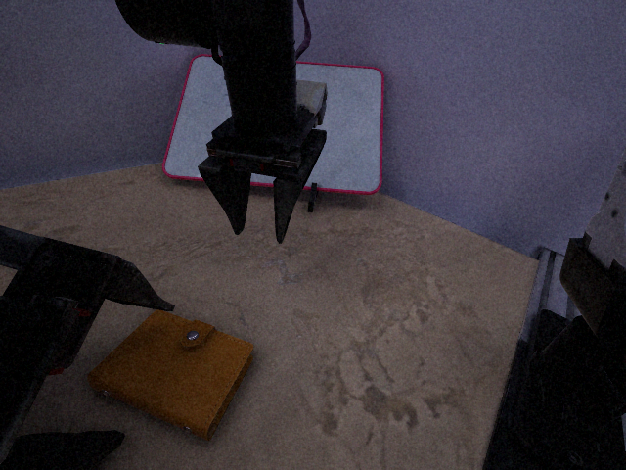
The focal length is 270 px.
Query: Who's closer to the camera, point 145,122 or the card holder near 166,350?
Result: the card holder near 166,350
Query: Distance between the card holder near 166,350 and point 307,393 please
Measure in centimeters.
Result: 12.6 centimetres
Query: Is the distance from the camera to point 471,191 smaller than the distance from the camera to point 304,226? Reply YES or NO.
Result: NO
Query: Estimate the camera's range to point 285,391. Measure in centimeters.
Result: 23.8 centimetres
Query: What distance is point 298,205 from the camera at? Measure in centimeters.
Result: 52.8 centimetres
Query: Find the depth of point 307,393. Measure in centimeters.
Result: 23.9 centimetres
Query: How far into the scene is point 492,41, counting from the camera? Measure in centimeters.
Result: 45.2 centimetres
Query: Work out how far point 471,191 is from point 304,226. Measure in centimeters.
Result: 34.8 centimetres
